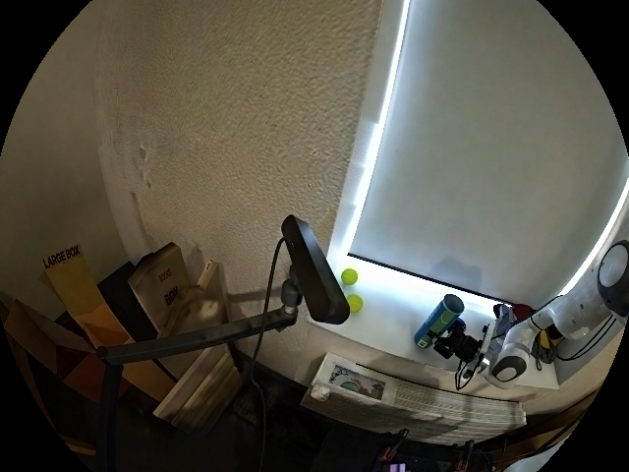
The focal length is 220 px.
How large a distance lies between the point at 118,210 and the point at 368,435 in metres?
1.78

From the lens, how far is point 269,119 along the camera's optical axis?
421 mm

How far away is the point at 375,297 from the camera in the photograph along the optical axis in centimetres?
78.5

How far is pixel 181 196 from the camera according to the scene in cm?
67.6

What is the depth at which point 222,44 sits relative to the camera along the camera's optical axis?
361 millimetres

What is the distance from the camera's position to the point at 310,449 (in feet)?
2.62

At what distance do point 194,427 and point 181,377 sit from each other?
0.30 metres

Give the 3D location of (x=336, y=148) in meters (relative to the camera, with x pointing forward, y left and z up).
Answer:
(0.400, -0.042, 0.165)

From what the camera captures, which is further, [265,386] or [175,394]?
[265,386]

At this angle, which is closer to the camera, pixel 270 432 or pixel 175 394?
pixel 175 394

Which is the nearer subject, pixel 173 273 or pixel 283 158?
pixel 283 158

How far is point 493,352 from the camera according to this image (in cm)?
43.3

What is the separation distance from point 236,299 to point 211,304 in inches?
5.32

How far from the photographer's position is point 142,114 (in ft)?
1.91

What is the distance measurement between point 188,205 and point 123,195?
29.16 inches

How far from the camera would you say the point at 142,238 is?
3.445ft

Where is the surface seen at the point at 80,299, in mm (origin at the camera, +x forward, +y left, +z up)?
(548, 1006, -272)
